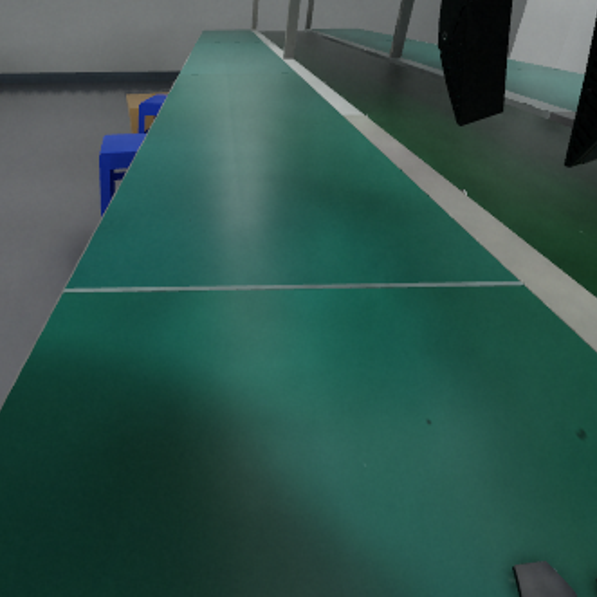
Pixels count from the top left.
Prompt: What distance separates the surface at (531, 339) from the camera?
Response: ~30.8 centimetres

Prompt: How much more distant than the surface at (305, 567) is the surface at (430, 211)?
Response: ~31.7 centimetres

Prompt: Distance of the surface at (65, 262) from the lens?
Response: ~174.7 centimetres

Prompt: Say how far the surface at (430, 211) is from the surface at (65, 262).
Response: ~169.4 centimetres

